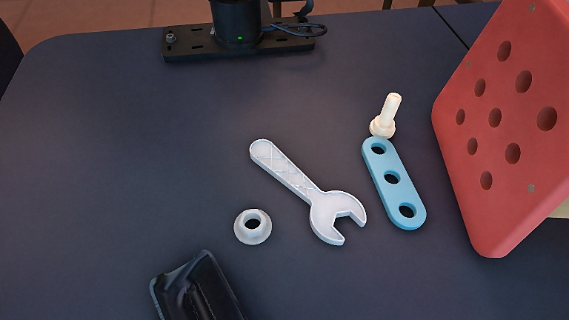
* **the white plastic bolt at column 379, row 126 → the light blue plastic strip at column 377, row 164 length:** 45mm
* **the white plastic nut at column 240, row 227 depth from viewpoint:** 262mm
* **the white plastic bolt at column 379, row 126 depth (from camera):** 326mm
* **the point at column 458, row 192 range from camera:** 288mm
* **the light blue plastic strip at column 377, row 164 depth value:** 306mm
* **the point at column 131, row 114 or the white plastic wrench at column 321, row 221 in front:** the white plastic wrench at column 321, row 221
* **the point at column 257, row 287 distance to camera:** 244mm
